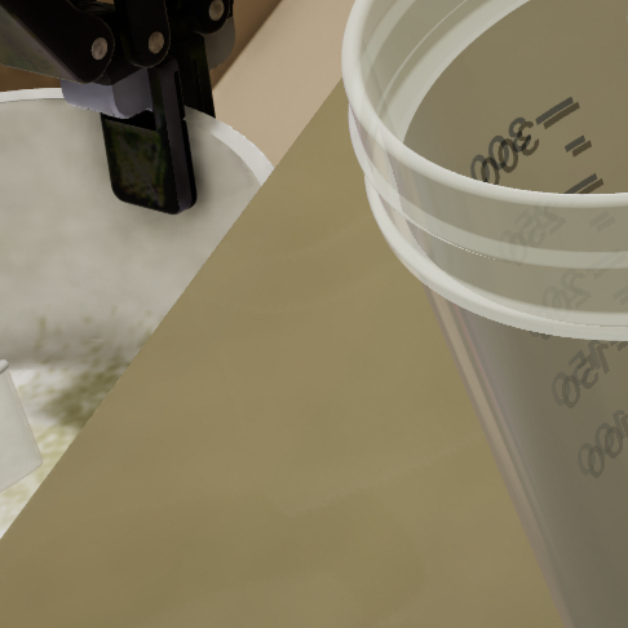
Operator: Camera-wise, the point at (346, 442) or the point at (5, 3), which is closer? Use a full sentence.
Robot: The nearer to the camera, of the point at (346, 442) and the point at (5, 3), is the point at (346, 442).
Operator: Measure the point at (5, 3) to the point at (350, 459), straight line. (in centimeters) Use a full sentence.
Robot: The segment joining the point at (5, 3) and the point at (350, 459) has a length of 17.3 centimeters.
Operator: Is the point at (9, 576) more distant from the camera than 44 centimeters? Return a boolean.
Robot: true
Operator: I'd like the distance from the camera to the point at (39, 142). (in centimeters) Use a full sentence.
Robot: The distance between the lens and the point at (39, 142) is 83.1 centimeters.
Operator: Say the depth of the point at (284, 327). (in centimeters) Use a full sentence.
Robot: The camera is separated from the point at (284, 327) by 64.8 centimeters.
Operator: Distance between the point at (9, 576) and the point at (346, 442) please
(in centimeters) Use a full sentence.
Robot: The vector from the point at (9, 576) to the point at (346, 442) has a length of 6.2 centimeters.
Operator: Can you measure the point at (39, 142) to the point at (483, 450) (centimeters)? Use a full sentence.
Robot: As the crow flies, the point at (39, 142) to the point at (483, 450) is 25.0 centimeters.
